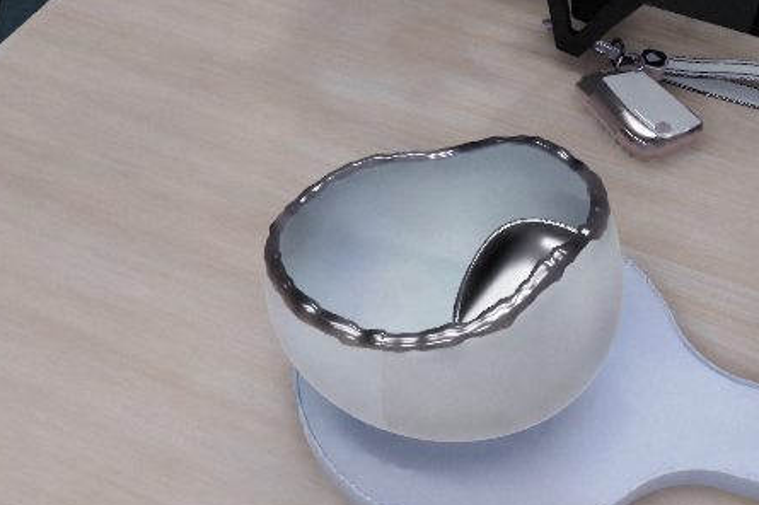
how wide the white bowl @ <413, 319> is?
123 mm.

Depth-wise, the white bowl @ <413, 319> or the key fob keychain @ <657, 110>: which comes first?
The white bowl.

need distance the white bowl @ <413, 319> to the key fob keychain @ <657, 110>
191 mm.

